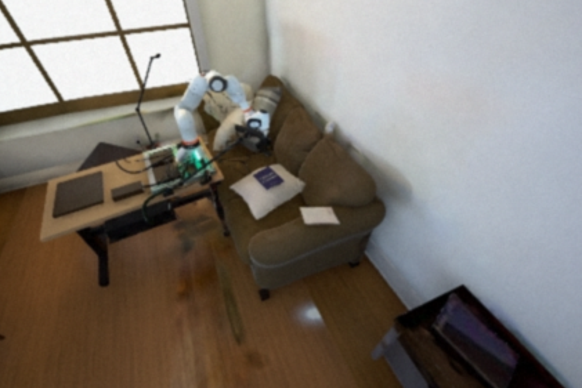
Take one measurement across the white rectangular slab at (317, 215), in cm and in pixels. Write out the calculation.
Actual size ≈ 19.4 cm
Edges: (303, 215), (335, 215)
Size in the image = 335 - 303 = 32 px
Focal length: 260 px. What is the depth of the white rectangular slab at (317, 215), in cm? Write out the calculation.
Distance = focal length * actual size / size in the image = 260 * 19.4 / 32 = 157.6 cm
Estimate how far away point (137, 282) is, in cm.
215.5
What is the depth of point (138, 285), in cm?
213.7
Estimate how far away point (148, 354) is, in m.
1.778
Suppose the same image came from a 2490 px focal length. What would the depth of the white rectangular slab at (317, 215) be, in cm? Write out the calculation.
Distance = focal length * actual size / size in the image = 2490 * 19.4 / 32 = 1509.6 cm
